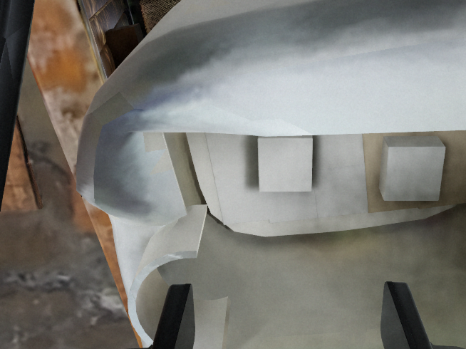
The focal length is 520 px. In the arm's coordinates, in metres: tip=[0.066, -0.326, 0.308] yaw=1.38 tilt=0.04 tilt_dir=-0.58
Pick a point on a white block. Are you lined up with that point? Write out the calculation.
White block: pixel (415, 175)
Spot straight below the gripper: (284, 91)
Gap right in the image: about 0.109 m
Gap up in the image: about -0.072 m
Image right, in the arm's axes = (cos(yaw), sin(yaw)) = (cos(1.38), sin(1.38)) = (0.190, 0.982)
Image up, in the arm's axes = (-sin(yaw), cos(yaw)) = (-0.982, 0.190)
Move = gap right * image right + gap up * image up = 0.109 * (0.190, 0.982) + (-0.072) * (-0.982, 0.190) = (0.091, 0.093) m
Goal = tip + move = (0.066, -0.326) + (0.091, 0.093) = (0.157, -0.233) m
Distance to move = sqrt(0.091^2 + 0.093^2) = 0.130 m
Lined up (within 0.02 m)? 0.130 >= 0.02, so no
